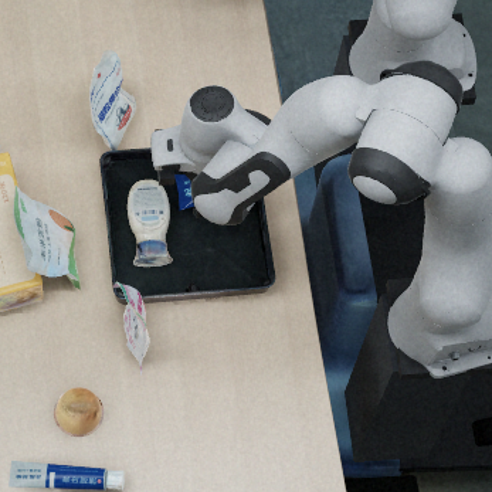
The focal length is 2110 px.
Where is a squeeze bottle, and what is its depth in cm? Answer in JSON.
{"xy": [152, 197], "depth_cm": 359.5}
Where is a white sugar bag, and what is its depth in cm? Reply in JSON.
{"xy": [111, 107], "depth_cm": 361.7}
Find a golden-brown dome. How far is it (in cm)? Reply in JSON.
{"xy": [73, 410], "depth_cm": 342.8}
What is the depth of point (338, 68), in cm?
387.0
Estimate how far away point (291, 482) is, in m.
3.438
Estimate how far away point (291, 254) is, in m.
3.606
